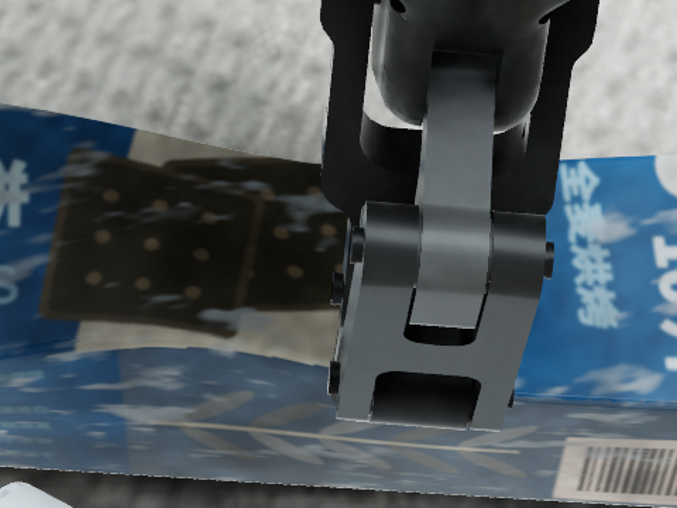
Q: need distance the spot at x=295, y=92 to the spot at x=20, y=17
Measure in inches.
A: 2.1
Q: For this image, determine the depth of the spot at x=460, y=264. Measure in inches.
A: 18.9
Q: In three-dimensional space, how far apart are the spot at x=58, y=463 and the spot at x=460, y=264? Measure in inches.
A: 6.8
